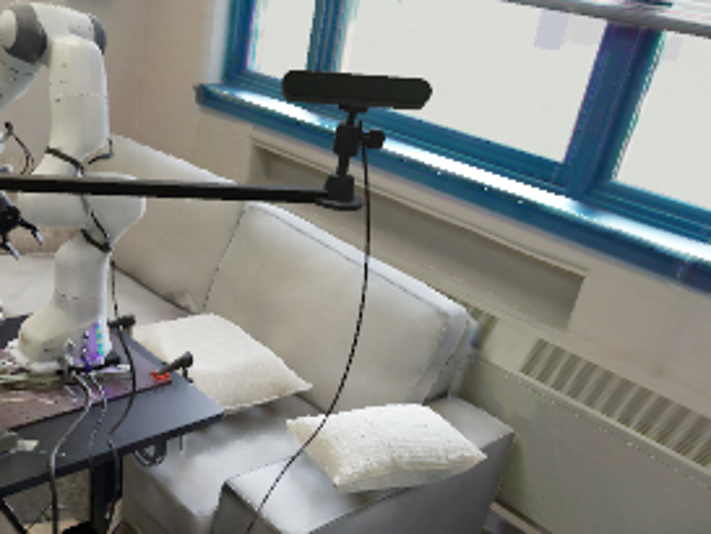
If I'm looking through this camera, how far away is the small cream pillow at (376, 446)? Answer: 1.85 meters.
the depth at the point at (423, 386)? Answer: 2.26 meters.
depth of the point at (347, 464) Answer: 1.81 meters.
